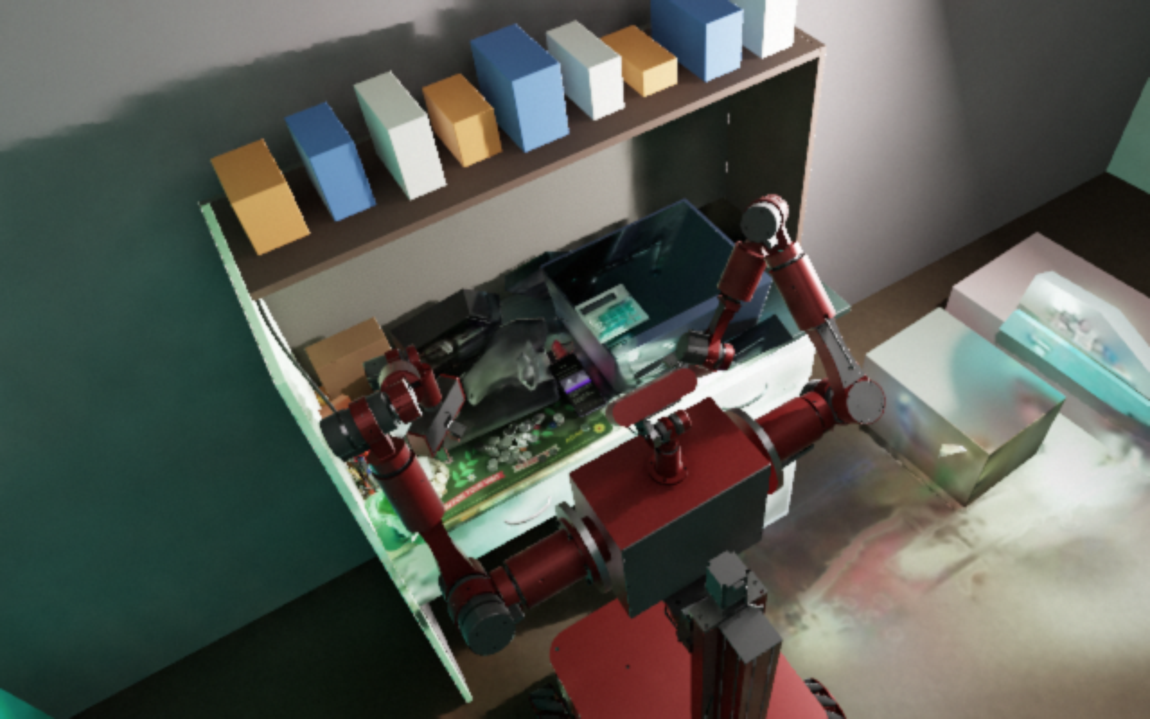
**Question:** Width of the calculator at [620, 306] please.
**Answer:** 0.13m

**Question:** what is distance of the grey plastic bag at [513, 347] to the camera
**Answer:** 2.12m

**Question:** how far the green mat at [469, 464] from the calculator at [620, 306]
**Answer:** 0.52m

